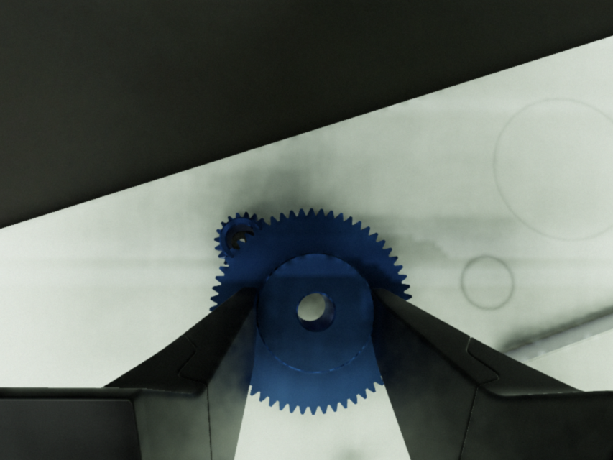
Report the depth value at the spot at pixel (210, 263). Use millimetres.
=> ~149 millimetres
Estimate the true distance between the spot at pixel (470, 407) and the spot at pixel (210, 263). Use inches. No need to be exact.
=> ~4 inches
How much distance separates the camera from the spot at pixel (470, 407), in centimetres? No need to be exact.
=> ~6 centimetres
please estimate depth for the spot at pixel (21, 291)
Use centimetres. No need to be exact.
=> ~14 centimetres
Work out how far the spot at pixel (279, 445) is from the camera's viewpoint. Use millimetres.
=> ~143 millimetres
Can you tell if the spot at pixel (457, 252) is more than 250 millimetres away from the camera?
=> nope
